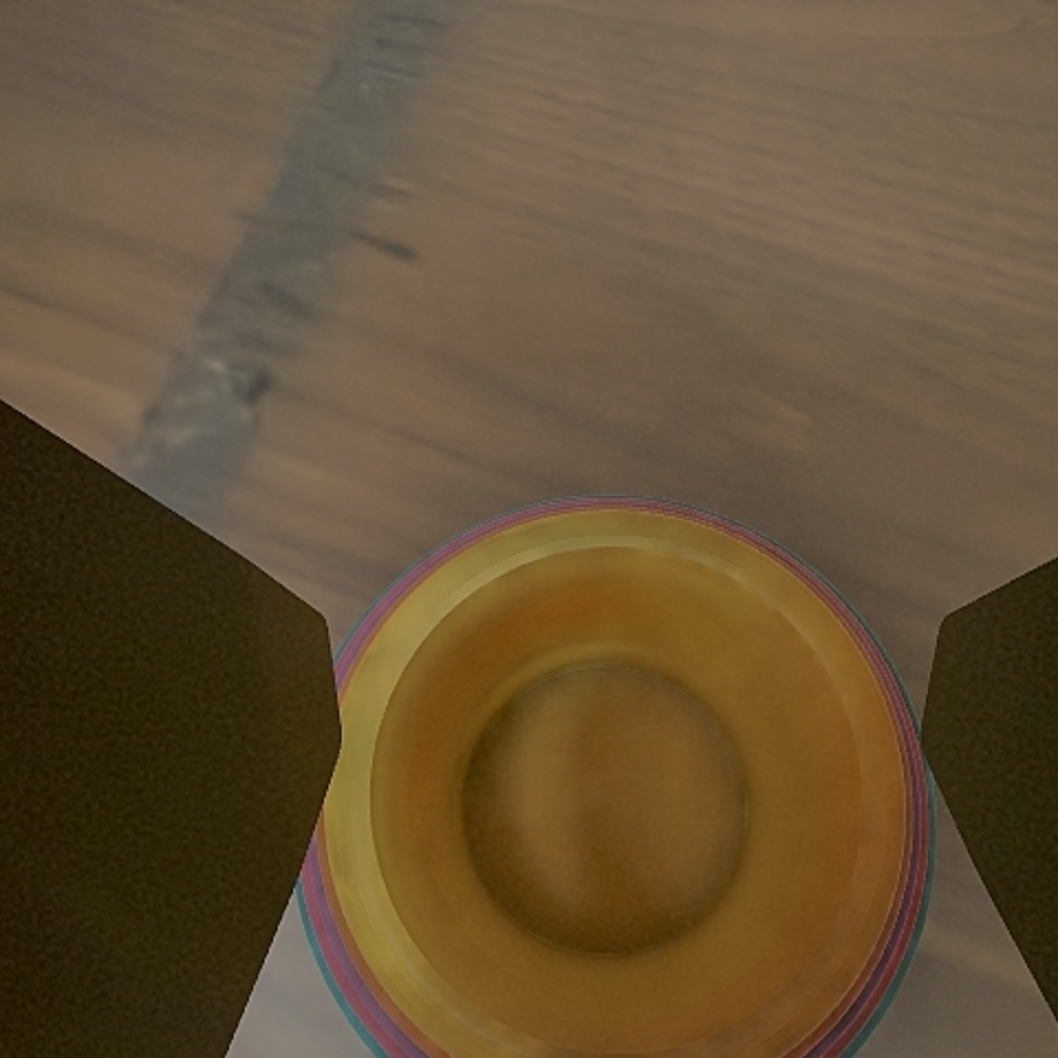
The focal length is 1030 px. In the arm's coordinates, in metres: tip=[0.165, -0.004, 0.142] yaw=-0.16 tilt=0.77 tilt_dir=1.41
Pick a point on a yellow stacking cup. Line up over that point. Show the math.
Yellow stacking cup: at (569, 810)
Going straight down, the gripper lands at: (612, 749)
Gap right in the picture ≈ -0.006 m
Gap up in the picture ≈ -0.008 m
Picture right, in the arm's axes = (cos(yaw), sin(yaw)) = (cos(-0.16), sin(-0.16)) = (0.987, -0.159)
Picture up, in the arm's axes = (-sin(yaw), cos(yaw)) = (0.159, 0.987)
Move = gap right · picture right + gap up · picture up = -0.006 · (0.987, -0.159) + (-0.008) · (0.159, 0.987) = (-0.007, -0.007) m
Target = tip + move = (0.165, -0.004) + (-0.007, -0.007) = (0.158, -0.011) m
Length of the move = √((-0.007)² + (-0.007)²) = 0.010 m
Lined up before the move (within 0.02 m)? 0.010 < 0.02, so yes
